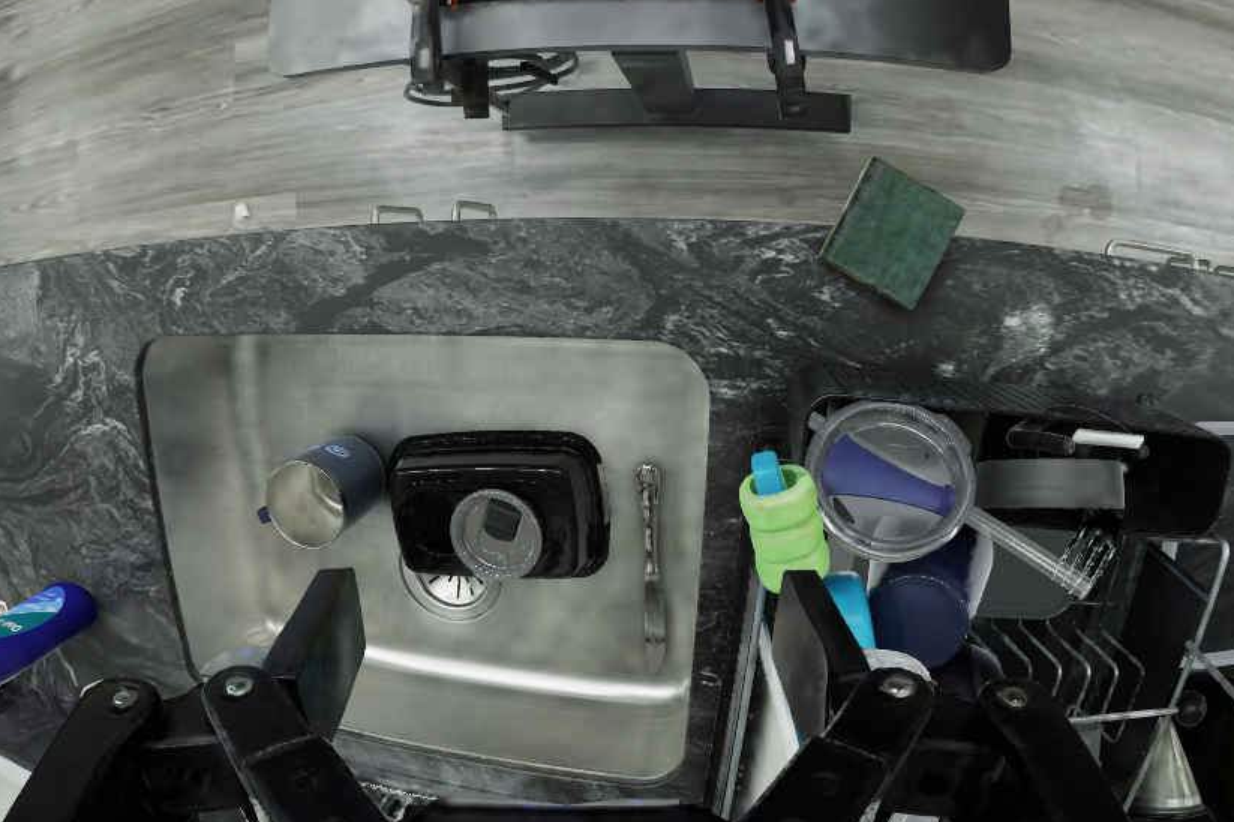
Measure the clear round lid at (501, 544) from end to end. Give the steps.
Real size ≈ 8.8 cm
Opposite edges: (475, 492), (518, 578)
Size in pixels = √((518 - 475)² + (578 - 492)²) = 96 px
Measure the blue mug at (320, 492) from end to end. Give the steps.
Real size ≈ 12.6 cm
Opposite edges: (275, 528), (373, 450)
Size in pixels = √((373 - 275)² + (528 - 450)²) = 125 px
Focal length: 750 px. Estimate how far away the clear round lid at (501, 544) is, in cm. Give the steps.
Distance from the camera = focal length × real size / size in pixels = 750 × 8.8 / 96 = 68.8 cm
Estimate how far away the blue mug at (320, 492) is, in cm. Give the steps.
Distance from the camera = focal length × real size / size in pixels = 750 × 12.6 / 125 = 75.6 cm
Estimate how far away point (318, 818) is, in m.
0.073
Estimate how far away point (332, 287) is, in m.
0.563
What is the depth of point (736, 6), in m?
0.471
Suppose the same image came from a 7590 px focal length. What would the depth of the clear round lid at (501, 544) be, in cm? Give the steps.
Distance from the camera = focal length × real size / size in pixels = 7590 × 8.8 / 96 = 695.8 cm
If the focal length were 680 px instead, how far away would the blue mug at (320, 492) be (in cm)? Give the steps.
Distance from the camera = focal length × real size / size in pixels = 680 × 12.6 / 125 = 68.5 cm
